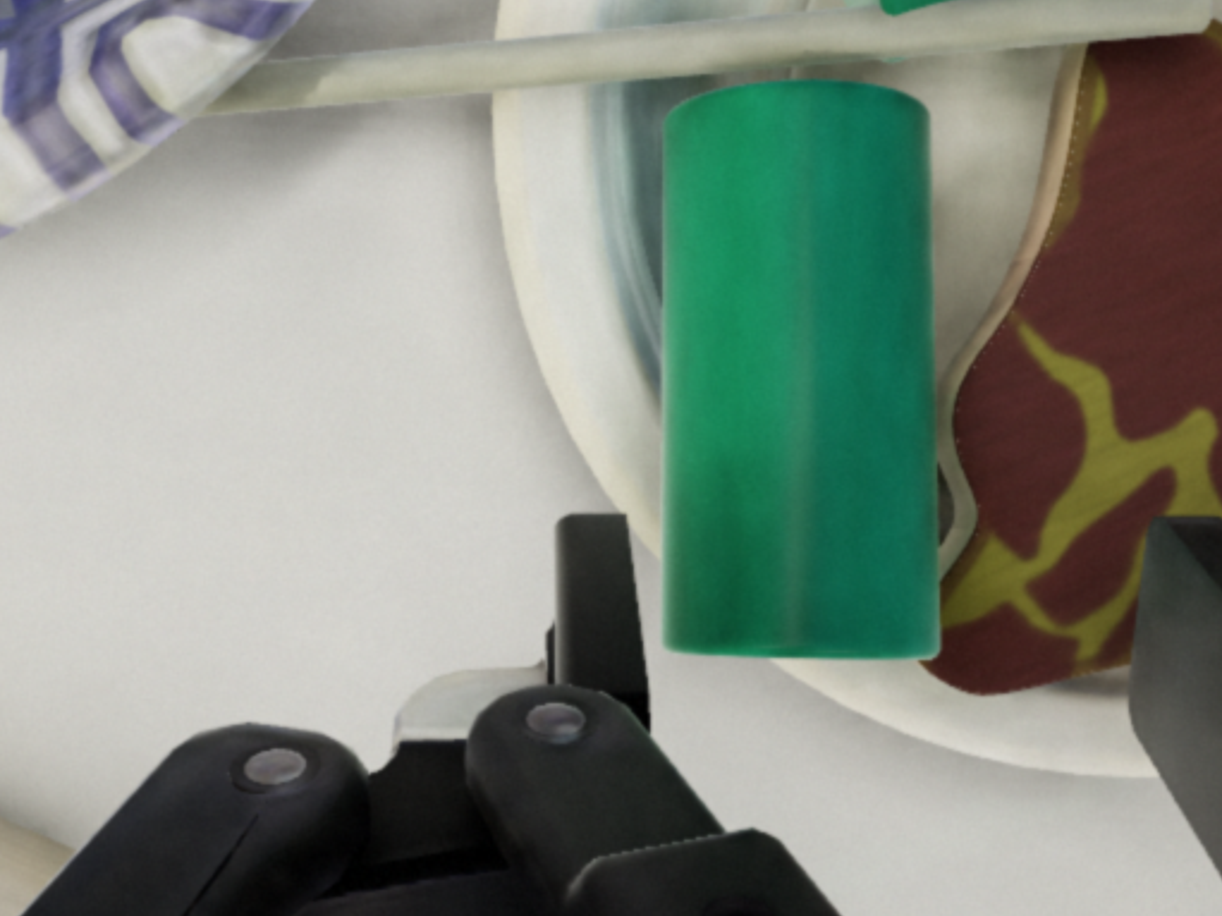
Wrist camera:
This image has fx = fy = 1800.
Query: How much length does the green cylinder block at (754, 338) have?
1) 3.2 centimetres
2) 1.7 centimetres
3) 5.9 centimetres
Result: 3
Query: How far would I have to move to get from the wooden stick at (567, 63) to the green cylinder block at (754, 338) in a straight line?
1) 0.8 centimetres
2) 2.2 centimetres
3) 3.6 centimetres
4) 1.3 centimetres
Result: 3
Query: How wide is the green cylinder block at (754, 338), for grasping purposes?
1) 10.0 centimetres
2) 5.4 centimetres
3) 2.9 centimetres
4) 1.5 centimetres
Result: 3
